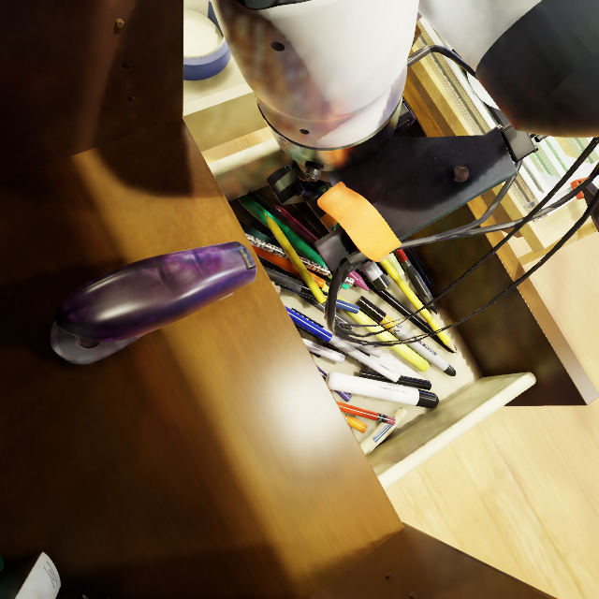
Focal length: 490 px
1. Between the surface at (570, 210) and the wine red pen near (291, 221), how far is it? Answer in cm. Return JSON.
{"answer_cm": 68}
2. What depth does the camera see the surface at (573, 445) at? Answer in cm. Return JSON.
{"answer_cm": 160}
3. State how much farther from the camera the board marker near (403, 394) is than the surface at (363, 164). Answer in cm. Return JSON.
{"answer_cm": 14}
